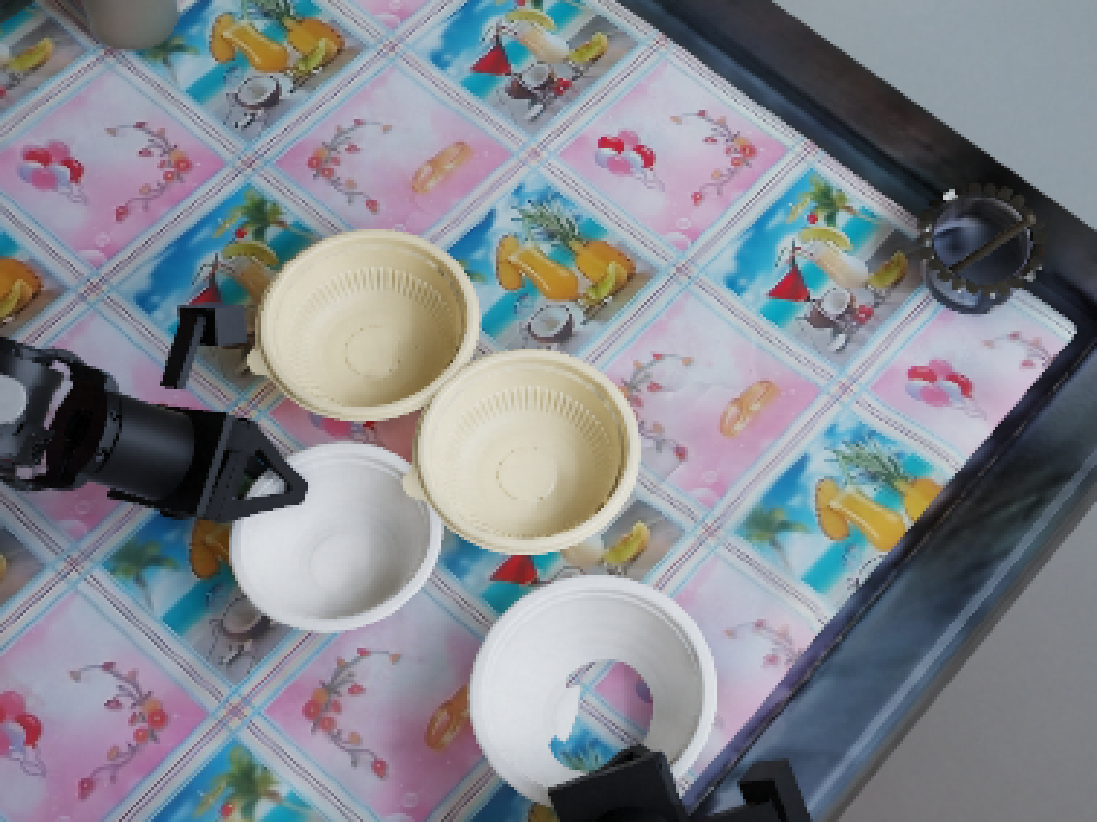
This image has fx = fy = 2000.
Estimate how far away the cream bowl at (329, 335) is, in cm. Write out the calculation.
Real span ≈ 15.2 cm
Edges: (261, 298), (472, 351)
Span in pixels = √((472 − 261)² + (351 − 298)²) = 218 px
Distance from the camera = focal length × real span ÷ span in pixels = 2000 × 15.2 ÷ 218 = 139.4 cm
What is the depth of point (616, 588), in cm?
129.8
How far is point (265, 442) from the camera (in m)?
1.296
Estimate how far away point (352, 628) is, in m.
1.274
